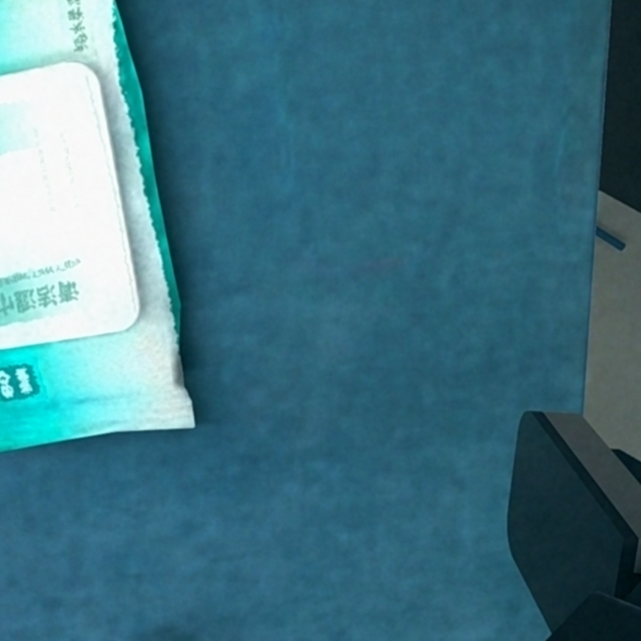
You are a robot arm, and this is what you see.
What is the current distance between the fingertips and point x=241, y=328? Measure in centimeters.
roughly 30.9 cm
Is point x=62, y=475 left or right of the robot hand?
left
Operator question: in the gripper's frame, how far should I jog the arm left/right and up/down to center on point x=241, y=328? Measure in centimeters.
right: 1.2 cm; down: 8.2 cm
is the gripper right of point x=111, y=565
yep
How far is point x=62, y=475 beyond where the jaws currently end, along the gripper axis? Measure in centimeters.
roughly 29.8 cm
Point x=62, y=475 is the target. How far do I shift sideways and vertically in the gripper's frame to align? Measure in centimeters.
left: 7.0 cm; down: 15.6 cm
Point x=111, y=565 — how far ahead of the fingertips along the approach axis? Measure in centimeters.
roughly 29.8 cm
